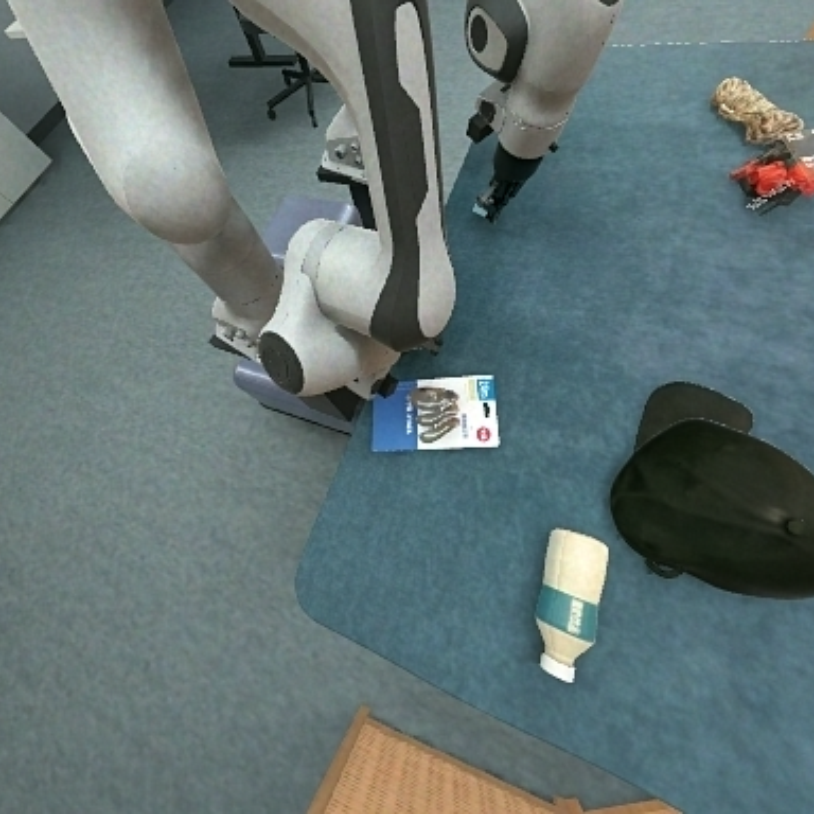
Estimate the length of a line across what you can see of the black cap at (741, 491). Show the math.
True size ≈ 18.3 cm
Endpoints: (704, 582), (763, 441)
Apparent size = √((763 − 704)² + (582 − 441)²) = 153 px
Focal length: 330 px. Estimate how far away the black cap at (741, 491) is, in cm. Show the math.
Distance = focal length × true size / apparent size = 330 × 18.3 / 153 = 39.5 cm
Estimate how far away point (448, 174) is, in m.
1.771
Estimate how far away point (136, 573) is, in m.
1.304
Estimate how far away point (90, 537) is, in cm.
139.5
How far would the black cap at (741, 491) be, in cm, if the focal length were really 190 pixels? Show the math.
Distance = focal length × true size / apparent size = 190 × 18.3 / 153 = 22.7 cm
